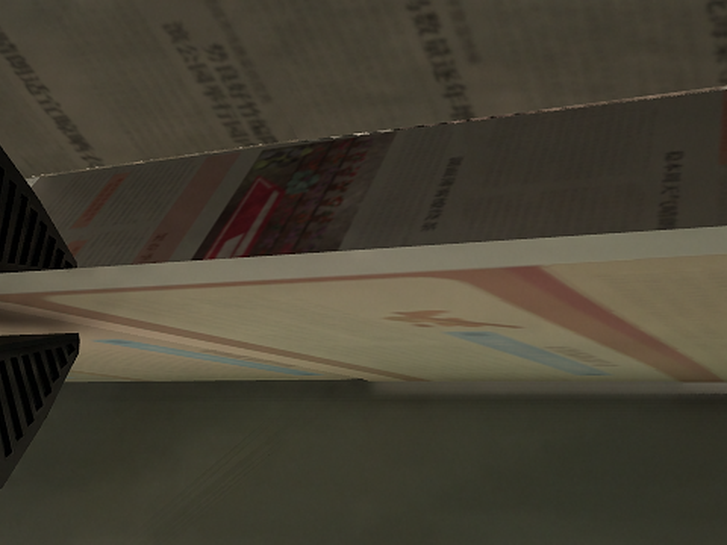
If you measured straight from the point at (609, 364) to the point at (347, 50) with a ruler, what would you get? 4.3 inches
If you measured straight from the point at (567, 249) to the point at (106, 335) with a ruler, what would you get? 5.4 inches
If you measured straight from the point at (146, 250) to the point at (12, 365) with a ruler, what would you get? 10.8 inches
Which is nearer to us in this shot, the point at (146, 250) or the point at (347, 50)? the point at (347, 50)
